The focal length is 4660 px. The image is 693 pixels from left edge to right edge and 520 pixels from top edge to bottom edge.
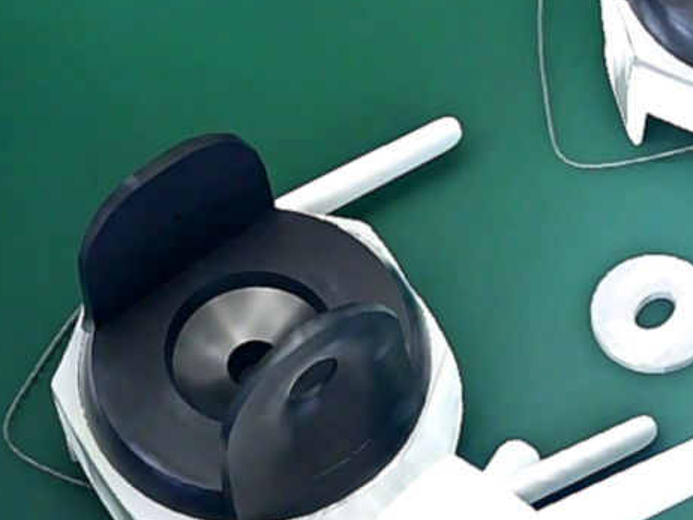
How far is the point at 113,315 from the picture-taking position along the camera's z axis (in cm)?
148.6

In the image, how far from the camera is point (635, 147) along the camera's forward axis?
158.6cm

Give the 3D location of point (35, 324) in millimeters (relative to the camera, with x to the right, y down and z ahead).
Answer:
(-105, 22, 1571)

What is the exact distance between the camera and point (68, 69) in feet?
5.31

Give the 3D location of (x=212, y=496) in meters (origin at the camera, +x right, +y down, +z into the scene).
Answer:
(-0.042, 0.074, 1.458)

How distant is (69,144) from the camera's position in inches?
63.15

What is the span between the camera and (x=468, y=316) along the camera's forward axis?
1.56 meters

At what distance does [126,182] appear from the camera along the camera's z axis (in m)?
1.44

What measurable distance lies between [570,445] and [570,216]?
0.09 metres

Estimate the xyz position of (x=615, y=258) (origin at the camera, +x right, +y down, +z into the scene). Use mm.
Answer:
(91, -1, 1566)

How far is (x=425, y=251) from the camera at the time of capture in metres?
1.57

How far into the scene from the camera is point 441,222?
1578 millimetres

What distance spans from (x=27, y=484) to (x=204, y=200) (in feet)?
0.45

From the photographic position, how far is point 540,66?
1.60m
